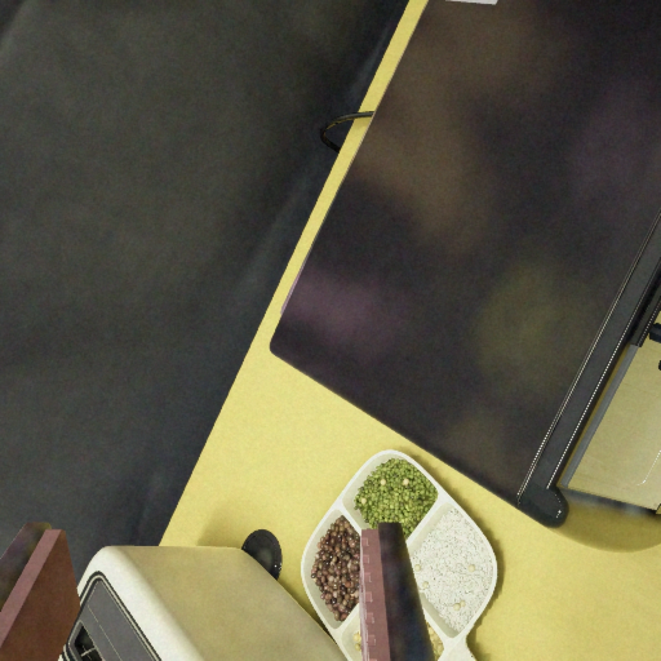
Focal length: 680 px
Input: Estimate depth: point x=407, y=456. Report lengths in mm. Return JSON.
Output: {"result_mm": 577}
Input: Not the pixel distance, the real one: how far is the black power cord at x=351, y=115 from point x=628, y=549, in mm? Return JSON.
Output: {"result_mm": 509}
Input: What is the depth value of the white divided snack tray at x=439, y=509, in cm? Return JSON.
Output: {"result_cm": 54.8}
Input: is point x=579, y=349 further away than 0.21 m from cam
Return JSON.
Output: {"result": true}
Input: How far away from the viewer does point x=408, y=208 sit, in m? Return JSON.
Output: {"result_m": 0.403}
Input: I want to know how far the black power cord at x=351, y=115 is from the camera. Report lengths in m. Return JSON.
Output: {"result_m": 0.719}
